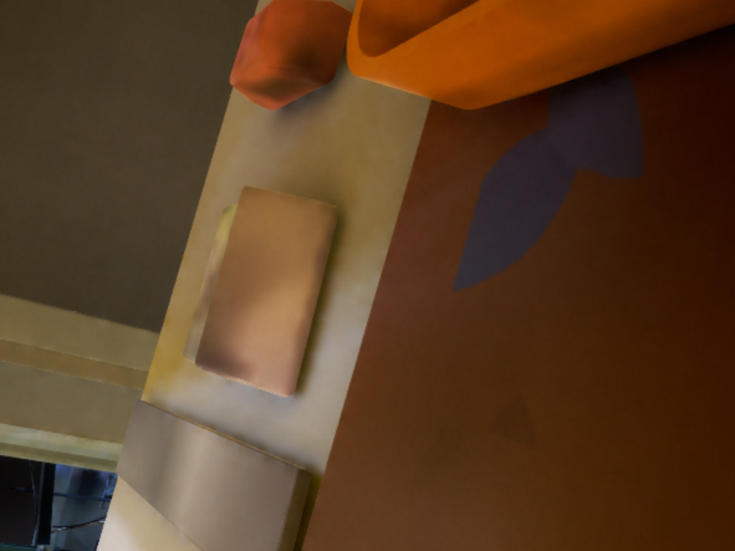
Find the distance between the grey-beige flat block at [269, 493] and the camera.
about 17.2 centimetres
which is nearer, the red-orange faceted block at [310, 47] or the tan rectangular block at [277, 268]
the tan rectangular block
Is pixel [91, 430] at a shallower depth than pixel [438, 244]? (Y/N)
N
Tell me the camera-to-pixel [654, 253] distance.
about 8.7 centimetres
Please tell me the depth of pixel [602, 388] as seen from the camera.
about 8.8 centimetres
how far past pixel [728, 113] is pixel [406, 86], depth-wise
about 2.9 centimetres
